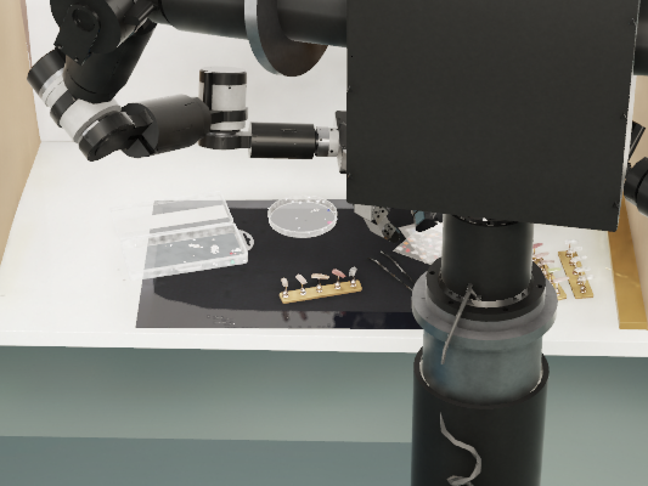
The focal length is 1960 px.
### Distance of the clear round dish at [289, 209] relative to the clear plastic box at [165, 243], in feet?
~0.7 ft.

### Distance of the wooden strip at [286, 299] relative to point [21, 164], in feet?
~1.7 ft.

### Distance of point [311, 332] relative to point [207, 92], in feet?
~1.2 ft.

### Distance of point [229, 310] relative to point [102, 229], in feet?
~0.9 ft.

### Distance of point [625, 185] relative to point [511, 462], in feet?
~1.2 ft.

